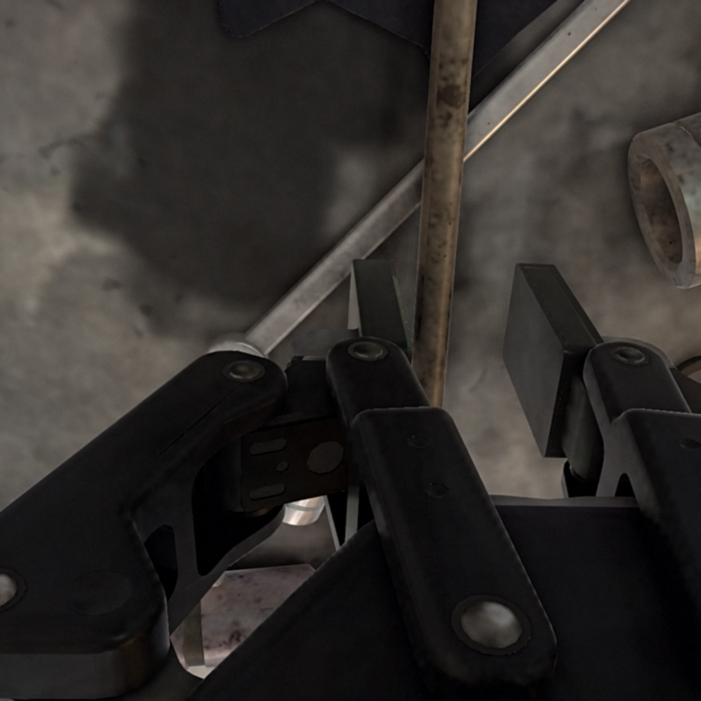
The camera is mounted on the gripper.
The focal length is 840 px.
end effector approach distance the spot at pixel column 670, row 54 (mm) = 12
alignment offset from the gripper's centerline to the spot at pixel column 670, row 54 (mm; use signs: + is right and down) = [42, -47]
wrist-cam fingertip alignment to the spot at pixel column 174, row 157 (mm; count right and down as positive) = [-54, -28]
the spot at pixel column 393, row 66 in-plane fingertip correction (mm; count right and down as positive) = [-11, -45]
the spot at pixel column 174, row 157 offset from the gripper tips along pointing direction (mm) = 11
